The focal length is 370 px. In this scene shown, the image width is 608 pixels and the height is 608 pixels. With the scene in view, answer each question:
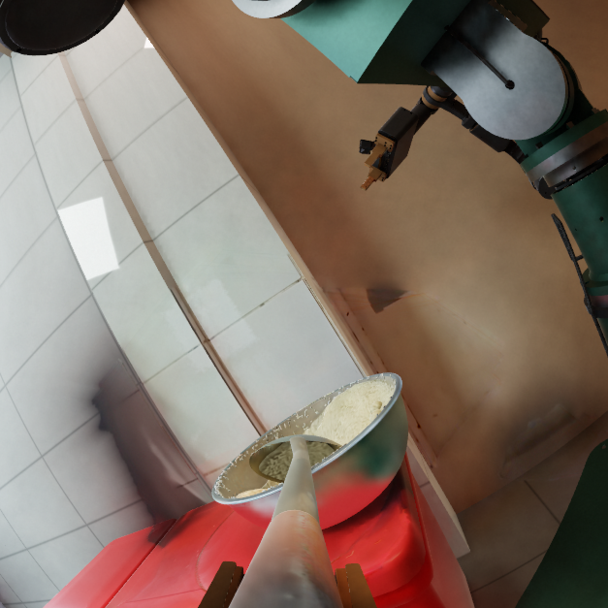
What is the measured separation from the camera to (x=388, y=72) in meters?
0.304

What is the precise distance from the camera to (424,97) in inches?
28.41

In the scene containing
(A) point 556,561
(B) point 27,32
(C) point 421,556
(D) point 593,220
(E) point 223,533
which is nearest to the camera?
(B) point 27,32

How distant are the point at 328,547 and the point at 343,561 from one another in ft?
0.163

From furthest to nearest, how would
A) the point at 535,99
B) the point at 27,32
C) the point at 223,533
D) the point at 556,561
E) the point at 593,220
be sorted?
the point at 223,533 > the point at 556,561 > the point at 593,220 > the point at 535,99 > the point at 27,32

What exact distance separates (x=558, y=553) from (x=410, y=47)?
2.515 feet

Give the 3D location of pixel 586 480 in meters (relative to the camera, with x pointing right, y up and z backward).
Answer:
(0.576, -0.348, -0.529)

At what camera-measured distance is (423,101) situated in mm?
731

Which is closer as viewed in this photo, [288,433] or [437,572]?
[437,572]

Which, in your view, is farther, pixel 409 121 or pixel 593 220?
pixel 409 121

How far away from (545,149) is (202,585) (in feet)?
2.429

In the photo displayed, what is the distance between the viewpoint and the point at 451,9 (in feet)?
0.799

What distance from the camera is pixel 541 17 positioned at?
0.313 metres

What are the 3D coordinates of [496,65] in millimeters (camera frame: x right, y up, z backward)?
(177, 225, -260)

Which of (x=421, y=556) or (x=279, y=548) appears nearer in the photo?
(x=279, y=548)

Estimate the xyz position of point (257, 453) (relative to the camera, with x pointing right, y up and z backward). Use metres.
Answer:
(-0.062, -0.197, -0.457)

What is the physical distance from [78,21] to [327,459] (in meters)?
0.461

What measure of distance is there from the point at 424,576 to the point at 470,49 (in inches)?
22.43

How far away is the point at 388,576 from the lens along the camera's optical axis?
324 millimetres

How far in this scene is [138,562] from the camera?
65.7 cm

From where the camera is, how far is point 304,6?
0.838ft

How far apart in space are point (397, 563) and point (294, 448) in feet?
0.593

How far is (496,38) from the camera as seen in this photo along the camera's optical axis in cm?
24.4
